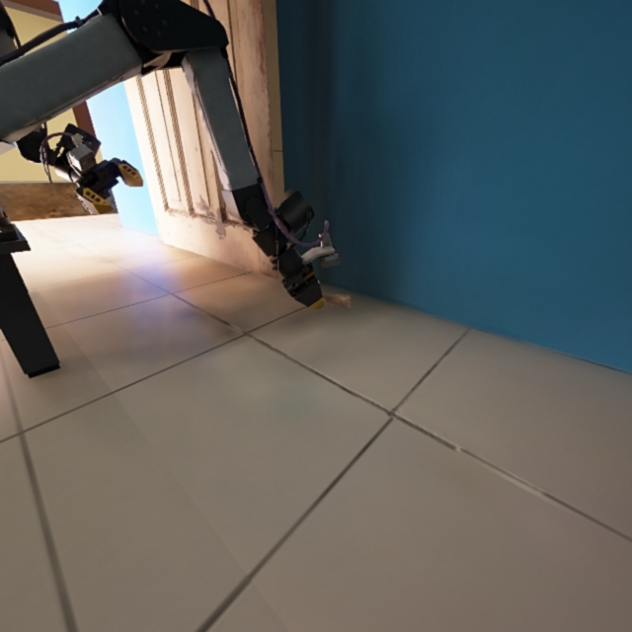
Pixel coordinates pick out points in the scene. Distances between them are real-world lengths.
Input: Tell me how far it is between point (188, 204) and point (245, 89). Roughly is fine. Write numbers in words.
Output: Forty-nine centimetres
Input: Point (94, 64) or point (84, 153): which one is nearer the camera?
Output: Point (94, 64)
Input: How far is point (218, 117) from me, looking through this camera? Roughly is fine. Write numbers in words.
Output: Forty-five centimetres
Input: Which object, point (2, 242) or point (317, 255), has more distance to the camera?
Output: Point (317, 255)
